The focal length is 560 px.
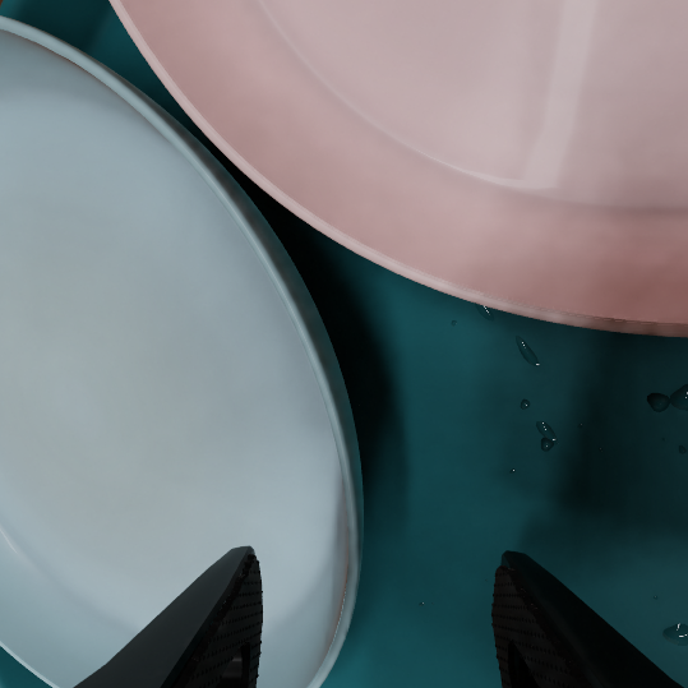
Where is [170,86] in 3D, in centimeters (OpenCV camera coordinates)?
(-2.7, -4.0, 8.7)

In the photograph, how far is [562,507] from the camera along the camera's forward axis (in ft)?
0.349

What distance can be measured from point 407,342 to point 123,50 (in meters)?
0.098

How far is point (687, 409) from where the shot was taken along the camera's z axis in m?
0.092

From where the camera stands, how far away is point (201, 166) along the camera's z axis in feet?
0.286

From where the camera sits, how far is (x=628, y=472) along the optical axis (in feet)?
0.325

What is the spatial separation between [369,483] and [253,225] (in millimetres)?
67

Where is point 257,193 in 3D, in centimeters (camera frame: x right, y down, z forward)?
(-1.9, -3.4, 12.4)

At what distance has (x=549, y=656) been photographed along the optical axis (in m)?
0.064

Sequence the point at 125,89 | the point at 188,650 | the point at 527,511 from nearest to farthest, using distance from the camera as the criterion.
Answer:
the point at 188,650, the point at 125,89, the point at 527,511

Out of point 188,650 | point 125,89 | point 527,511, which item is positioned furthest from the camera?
point 527,511

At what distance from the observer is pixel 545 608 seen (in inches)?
2.74

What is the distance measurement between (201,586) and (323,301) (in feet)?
0.211

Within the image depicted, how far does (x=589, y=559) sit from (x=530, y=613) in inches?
1.69

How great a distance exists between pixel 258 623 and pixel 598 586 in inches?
2.54

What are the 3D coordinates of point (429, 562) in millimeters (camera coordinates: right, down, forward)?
(19, 48, 124)

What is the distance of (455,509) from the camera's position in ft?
0.386

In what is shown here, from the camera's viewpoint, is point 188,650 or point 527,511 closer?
point 188,650

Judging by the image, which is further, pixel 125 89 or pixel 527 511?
pixel 527 511

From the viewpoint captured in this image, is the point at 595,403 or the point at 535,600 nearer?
the point at 535,600

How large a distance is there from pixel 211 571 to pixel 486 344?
0.205 feet

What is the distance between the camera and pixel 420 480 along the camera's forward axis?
120 mm

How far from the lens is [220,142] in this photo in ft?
0.284
